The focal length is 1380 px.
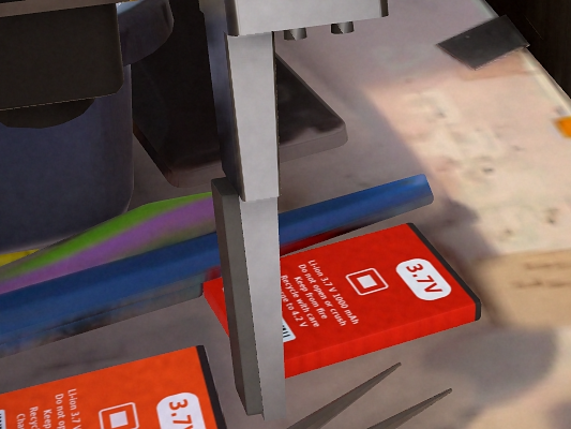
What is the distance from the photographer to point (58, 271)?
301 millimetres

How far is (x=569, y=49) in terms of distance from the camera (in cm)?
140.8

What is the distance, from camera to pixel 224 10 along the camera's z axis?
223mm

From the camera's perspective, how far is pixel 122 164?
0.320m

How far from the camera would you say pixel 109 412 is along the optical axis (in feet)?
0.871

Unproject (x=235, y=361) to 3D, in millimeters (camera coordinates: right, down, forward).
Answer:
(-9, 28, 259)

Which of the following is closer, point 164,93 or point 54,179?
point 54,179

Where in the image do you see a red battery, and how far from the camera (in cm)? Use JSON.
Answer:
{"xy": [350, 314], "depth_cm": 29.2}

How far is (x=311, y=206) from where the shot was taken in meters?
0.325

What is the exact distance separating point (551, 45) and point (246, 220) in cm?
123.2

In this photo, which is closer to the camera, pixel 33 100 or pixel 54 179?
pixel 33 100

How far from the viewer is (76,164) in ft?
1.022

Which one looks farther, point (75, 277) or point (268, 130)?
point (75, 277)

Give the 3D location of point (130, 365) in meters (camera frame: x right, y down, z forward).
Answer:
(-0.031, 0.030, 0.277)

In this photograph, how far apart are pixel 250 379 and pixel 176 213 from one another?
72mm

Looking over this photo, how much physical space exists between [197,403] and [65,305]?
1.67 inches

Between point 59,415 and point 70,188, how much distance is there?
66 mm

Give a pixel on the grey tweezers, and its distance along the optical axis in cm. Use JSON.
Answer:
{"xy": [307, 422], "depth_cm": 26.7}

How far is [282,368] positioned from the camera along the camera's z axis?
25.1cm
